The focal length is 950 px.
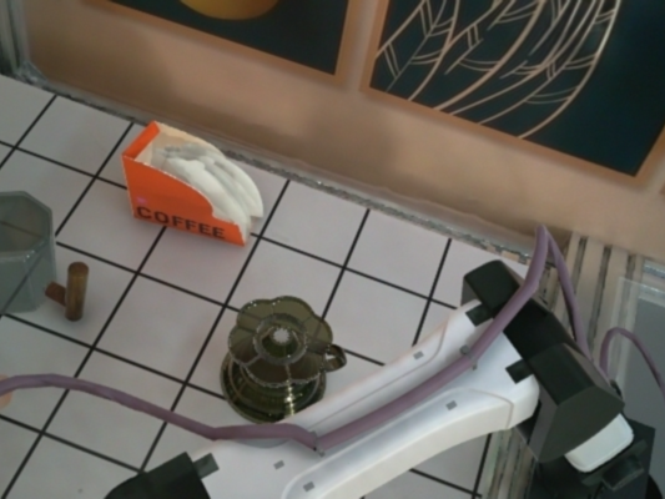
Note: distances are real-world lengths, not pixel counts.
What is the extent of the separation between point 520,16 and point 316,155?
33.8 cm

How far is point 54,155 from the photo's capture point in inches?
42.51

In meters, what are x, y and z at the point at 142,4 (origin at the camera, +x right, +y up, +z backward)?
(-0.216, 0.279, -1.078)

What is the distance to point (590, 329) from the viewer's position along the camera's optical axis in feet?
3.46

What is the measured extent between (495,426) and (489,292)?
74 millimetres

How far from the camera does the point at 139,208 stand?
1.02 m

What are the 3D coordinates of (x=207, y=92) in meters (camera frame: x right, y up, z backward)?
(-0.152, 0.191, -1.154)

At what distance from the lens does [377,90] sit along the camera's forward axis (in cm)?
106.4

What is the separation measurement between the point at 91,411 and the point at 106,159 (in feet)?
1.05

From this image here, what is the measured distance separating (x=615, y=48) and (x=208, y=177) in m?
0.42

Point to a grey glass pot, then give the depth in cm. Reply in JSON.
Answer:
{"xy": [15, 273], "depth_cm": 89.2}

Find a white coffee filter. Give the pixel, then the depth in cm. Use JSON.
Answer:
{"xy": [247, 190], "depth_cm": 103.1}

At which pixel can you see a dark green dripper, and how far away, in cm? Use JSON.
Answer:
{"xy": [290, 387], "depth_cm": 90.2}

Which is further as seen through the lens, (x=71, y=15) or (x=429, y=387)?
(x=71, y=15)

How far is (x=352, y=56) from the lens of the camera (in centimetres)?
103.9

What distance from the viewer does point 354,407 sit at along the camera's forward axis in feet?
1.64

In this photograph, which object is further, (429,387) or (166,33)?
(166,33)

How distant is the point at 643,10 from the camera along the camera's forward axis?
2.899ft

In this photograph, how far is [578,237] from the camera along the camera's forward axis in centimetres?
112.2

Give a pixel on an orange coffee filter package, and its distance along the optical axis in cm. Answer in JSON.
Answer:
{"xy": [151, 185], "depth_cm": 96.2}

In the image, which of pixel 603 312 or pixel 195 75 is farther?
pixel 195 75
